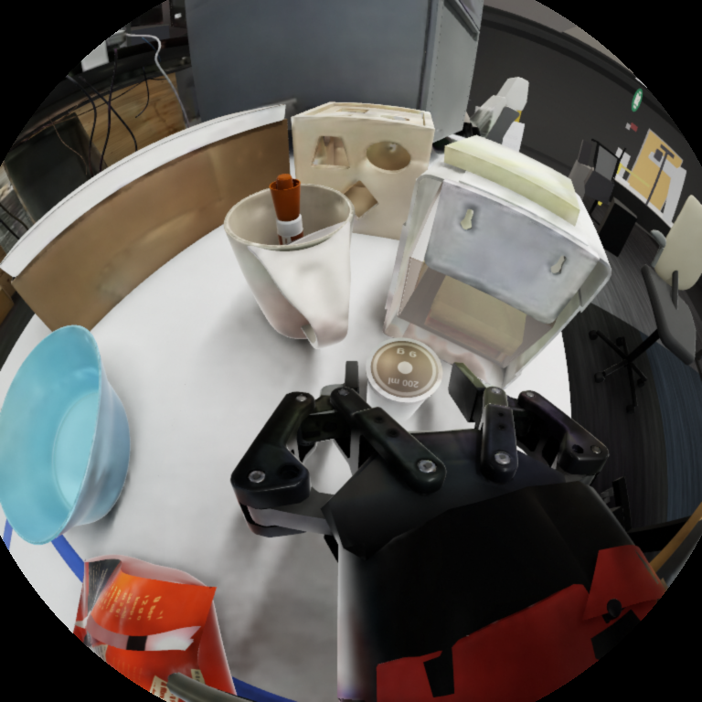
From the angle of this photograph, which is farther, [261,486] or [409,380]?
[409,380]

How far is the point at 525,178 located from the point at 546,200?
1.6 centimetres

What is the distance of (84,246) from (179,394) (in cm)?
19.8

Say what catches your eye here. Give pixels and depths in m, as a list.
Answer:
- plastic box [516, 289]: 0.127 m
- chair [655, 297]: 0.675 m
- long cardboard box [186, 178]: 0.234 m
- small white cup [409, 373]: 0.156 m
- blue bowl [58, 451]: 0.142 m

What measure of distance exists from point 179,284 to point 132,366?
106 mm

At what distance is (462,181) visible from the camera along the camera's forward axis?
0.11 meters

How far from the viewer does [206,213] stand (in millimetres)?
289

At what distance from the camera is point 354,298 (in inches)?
9.83

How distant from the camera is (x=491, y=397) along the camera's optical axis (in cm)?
11.6

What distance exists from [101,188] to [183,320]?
0.571 ft

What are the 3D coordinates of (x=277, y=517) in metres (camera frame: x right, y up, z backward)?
(-0.022, -0.050, -0.070)

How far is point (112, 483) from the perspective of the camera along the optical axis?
0.12 m

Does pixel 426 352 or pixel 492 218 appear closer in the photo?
pixel 492 218

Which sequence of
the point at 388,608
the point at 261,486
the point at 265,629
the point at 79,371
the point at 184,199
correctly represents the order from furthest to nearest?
1. the point at 184,199
2. the point at 79,371
3. the point at 265,629
4. the point at 261,486
5. the point at 388,608

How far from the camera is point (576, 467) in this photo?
7.1cm

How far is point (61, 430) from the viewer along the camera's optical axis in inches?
6.05

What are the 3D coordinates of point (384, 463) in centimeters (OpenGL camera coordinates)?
(1.1, -3.6, -8.1)

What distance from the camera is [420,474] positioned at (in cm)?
6.8
